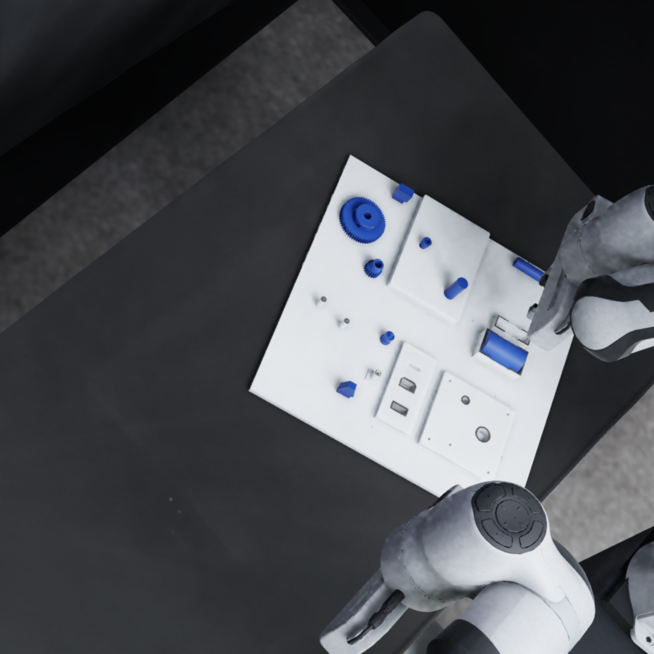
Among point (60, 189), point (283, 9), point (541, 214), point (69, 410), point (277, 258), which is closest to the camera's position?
point (69, 410)

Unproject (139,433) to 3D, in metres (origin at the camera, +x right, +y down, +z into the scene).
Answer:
(-0.221, 0.125, 2.171)

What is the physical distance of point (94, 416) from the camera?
215.4cm

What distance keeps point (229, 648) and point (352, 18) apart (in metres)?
1.719

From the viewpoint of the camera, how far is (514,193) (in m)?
2.550

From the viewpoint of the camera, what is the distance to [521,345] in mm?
2445

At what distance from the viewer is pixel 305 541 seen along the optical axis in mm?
2212

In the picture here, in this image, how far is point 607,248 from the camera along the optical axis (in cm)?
219.6

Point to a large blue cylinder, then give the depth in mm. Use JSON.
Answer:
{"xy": [490, 345], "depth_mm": 2390}

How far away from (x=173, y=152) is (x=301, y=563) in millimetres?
1244

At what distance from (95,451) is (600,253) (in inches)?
25.44

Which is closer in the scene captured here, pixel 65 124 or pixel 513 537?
pixel 513 537

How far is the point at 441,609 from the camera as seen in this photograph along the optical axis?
225.6 centimetres

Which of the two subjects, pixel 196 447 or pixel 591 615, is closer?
pixel 591 615

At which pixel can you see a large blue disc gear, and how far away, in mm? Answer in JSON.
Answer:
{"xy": [368, 228], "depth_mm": 2393}

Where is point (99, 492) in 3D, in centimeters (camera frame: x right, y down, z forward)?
(-26.2, 19.0, 212.2)

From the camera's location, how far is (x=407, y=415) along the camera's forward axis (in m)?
2.322

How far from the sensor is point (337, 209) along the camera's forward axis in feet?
7.891

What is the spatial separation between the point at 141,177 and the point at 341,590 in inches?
47.72
